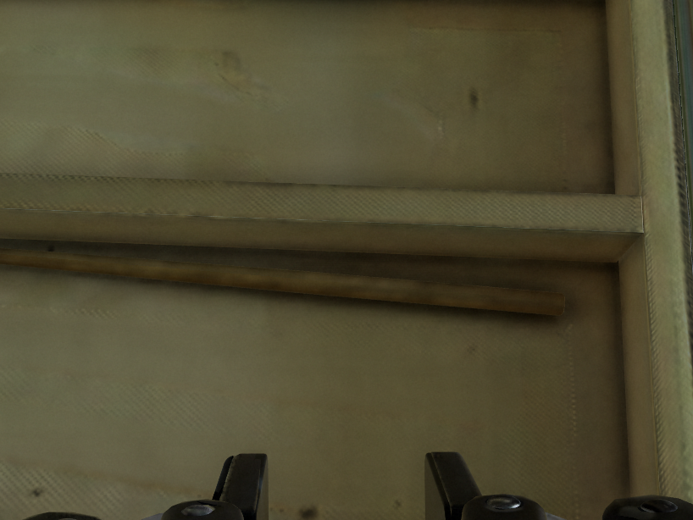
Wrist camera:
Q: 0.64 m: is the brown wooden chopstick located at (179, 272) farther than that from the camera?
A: no
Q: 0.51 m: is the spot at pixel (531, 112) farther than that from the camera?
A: no
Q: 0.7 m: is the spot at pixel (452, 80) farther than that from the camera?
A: no
